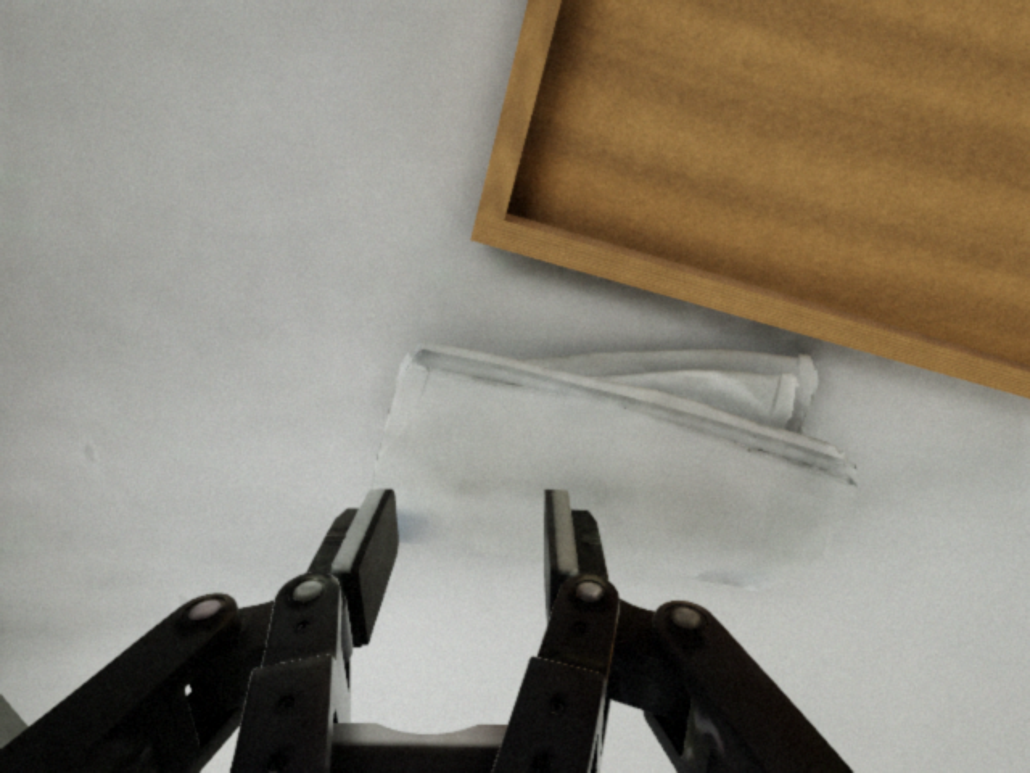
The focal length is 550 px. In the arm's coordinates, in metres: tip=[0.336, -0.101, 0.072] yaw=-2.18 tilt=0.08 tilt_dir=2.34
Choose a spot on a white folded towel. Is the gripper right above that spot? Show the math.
White folded towel: at (453, 451)
Going straight down, the gripper lands at: (476, 472)
Offset right in the picture ≈ -0.007 m
Offset up in the picture ≈ 0.007 m
Picture right, in the arm's axes = (cos(yaw), sin(yaw)) = (cos(-2.18), sin(-2.18)) = (-0.572, -0.820)
Picture up, in the arm's axes = (-sin(yaw), cos(yaw)) = (0.820, -0.572)
Move = offset right · picture right + offset up · picture up = -0.007 · (-0.572, -0.820) + 0.007 · (0.820, -0.572) = (0.010, 0.002) m
Target = tip + move = (0.336, -0.101) + (0.010, 0.002) = (0.346, -0.099) m
Length of the move = √(0.010² + 0.002²) = 0.010 m
Lined up (within 0.02 m)? 0.010 < 0.02, so yes
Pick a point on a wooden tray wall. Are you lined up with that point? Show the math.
Wooden tray wall: at (715, 287)
Going straight down, the gripper lands at: (476, 472)
Offset right in the picture ≈ 0.072 m
Offset up in the picture ≈ 0.058 m
Picture right, in the arm's axes = (cos(yaw), sin(yaw)) = (cos(-2.18), sin(-2.18)) = (-0.572, -0.820)
Picture up, in the arm's axes = (-sin(yaw), cos(yaw)) = (0.820, -0.572)
Move = offset right · picture right + offset up · picture up = 0.072 · (-0.572, -0.820) + 0.058 · (0.820, -0.572) = (0.006, -0.092) m
Target = tip + move = (0.336, -0.101) + (0.006, -0.092) = (0.342, -0.193) m
Length of the move = √(0.006² + (-0.092)²) = 0.092 m
Lined up (within 0.02 m)? 0.092 ≥ 0.02, so no
